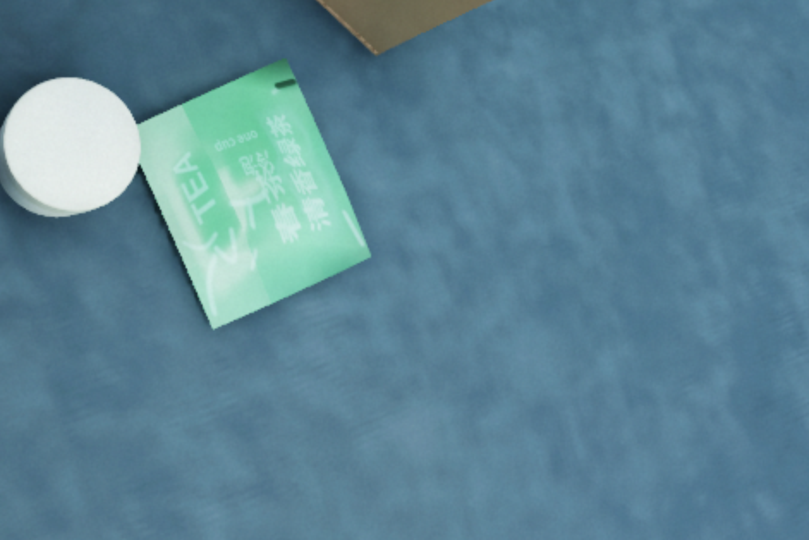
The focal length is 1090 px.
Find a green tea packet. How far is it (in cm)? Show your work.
Location: (265, 153)
Endpoints: (206, 94), (293, 292)
Size in pixels = √((293 - 206)² + (292 - 94)²) = 216 px
Actual size ≈ 10.1 cm
Distance = focal length × actual size / size in pixels = 1090 × 10.1 / 216 = 51.0 cm
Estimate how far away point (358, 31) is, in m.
0.539
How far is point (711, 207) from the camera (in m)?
0.640
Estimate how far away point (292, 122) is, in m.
0.524
